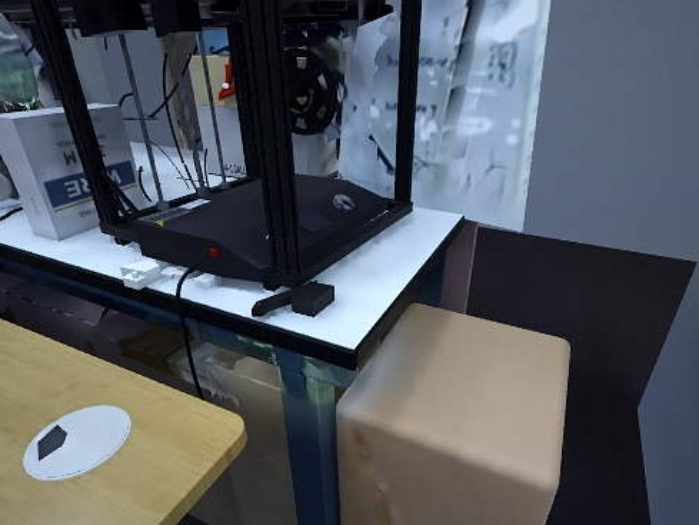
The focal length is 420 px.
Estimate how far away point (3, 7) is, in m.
1.208
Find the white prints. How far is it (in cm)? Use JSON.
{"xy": [152, 272], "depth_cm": 63.2}
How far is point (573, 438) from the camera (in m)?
1.415
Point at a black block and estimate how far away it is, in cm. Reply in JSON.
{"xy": [316, 295], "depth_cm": 56.3}
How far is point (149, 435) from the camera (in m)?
0.437
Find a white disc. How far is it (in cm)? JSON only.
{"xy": [82, 445], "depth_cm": 42.2}
